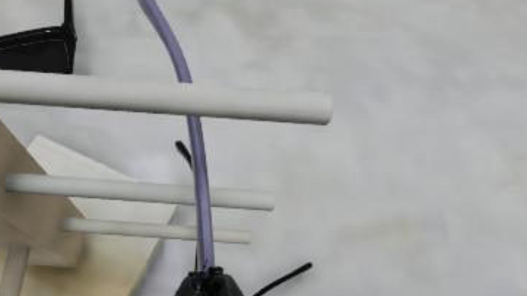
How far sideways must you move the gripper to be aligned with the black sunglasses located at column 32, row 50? Left 0.102 m
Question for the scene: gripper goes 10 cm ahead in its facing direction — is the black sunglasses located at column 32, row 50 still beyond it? Yes
